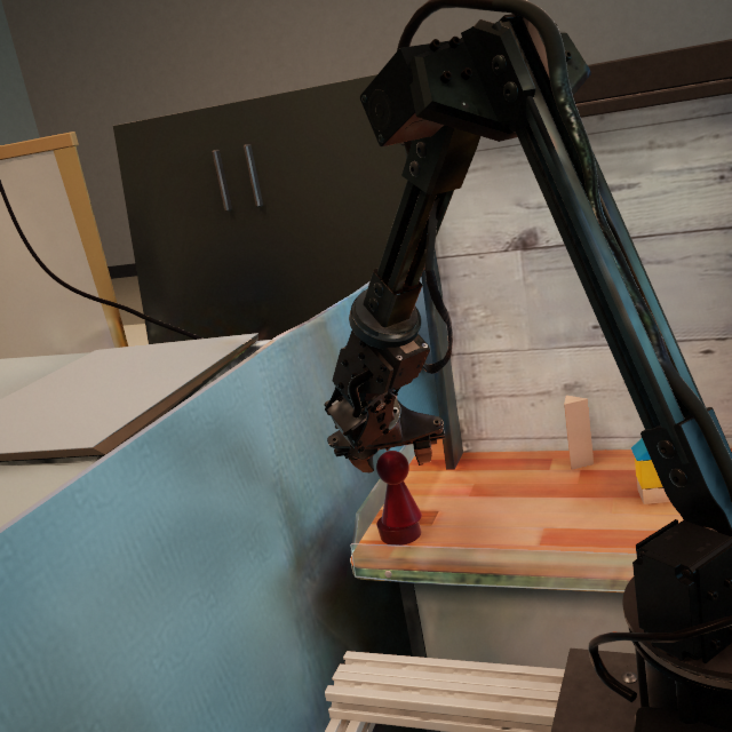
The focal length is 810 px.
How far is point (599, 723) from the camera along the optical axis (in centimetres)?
43.0

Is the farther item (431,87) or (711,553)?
(431,87)

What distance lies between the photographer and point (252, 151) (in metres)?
1.561

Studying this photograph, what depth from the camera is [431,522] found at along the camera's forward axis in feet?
2.619

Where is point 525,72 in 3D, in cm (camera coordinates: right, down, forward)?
(7.3, -13.3, 36.8)

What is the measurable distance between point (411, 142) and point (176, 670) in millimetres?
439

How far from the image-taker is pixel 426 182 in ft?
1.479

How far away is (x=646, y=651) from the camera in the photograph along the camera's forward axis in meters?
0.375

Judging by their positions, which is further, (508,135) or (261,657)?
(261,657)

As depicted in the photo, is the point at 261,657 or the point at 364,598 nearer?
the point at 261,657

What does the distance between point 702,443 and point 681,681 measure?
105mm

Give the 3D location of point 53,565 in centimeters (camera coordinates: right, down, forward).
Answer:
(-21.3, 13.6, 55.1)

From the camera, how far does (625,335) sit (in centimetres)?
36.7

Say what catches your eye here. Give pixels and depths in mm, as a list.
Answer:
- light wooden block (580, 436): 843 mm

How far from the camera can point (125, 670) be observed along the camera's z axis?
588 mm

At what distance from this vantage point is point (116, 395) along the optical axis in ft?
2.517

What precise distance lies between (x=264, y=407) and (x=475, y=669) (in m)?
0.392

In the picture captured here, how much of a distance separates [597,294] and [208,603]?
454mm
